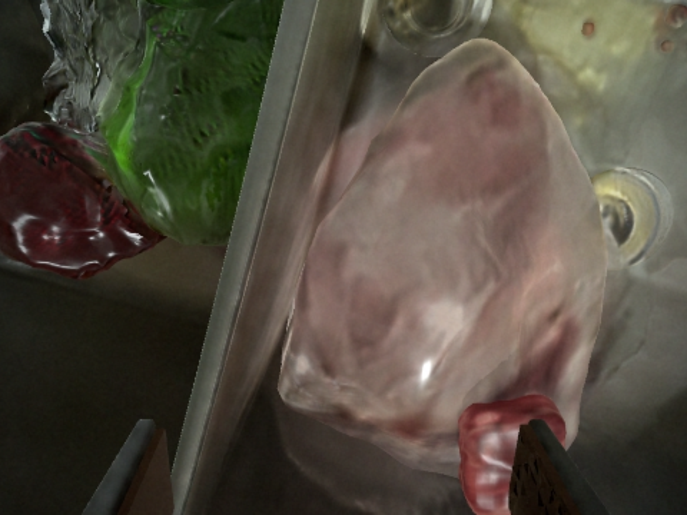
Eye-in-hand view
The distance between the camera and the spot at pixel (450, 209) comes out to 28 centimeters.
The spot at pixel (7, 218) appears at a camera distance of 31 centimeters.
The distance between the camera and the spot at pixel (189, 35) comes out to 32 centimeters.
In camera coordinates, the spot at pixel (457, 133) has a depth of 30 centimeters.
Depth-wise, of the spot at pixel (156, 376) and the spot at pixel (191, 10), the nearer is the spot at pixel (191, 10).
The spot at pixel (450, 209) and the spot at pixel (7, 218) sit about 26 centimeters from each other.
